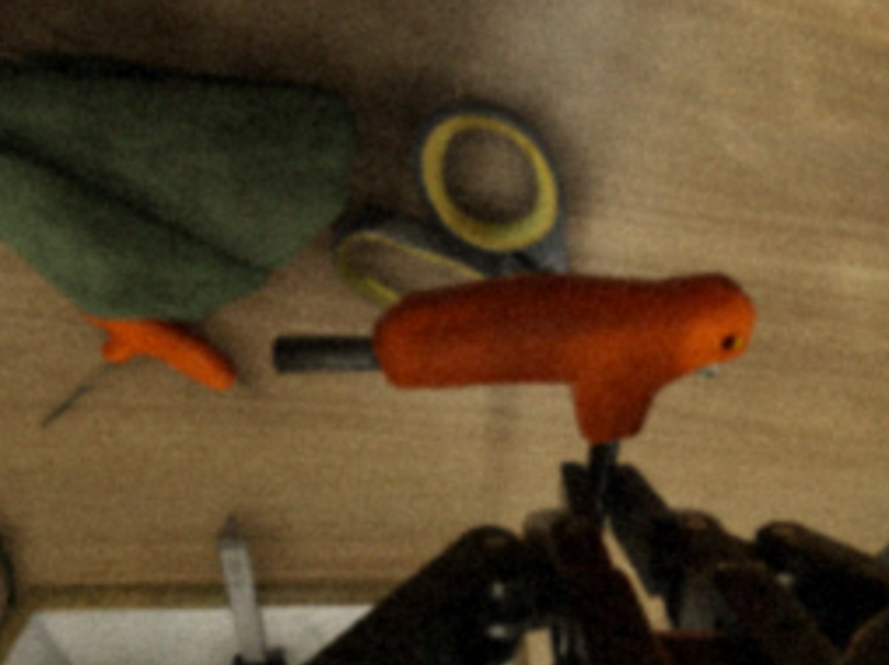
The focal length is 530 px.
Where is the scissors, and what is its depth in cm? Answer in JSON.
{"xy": [537, 243], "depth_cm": 20.4}
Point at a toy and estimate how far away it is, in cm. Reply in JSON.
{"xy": [162, 180], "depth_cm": 15.2}
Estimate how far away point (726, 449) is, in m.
0.330
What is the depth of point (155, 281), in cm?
17.6
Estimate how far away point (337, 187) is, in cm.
16.9
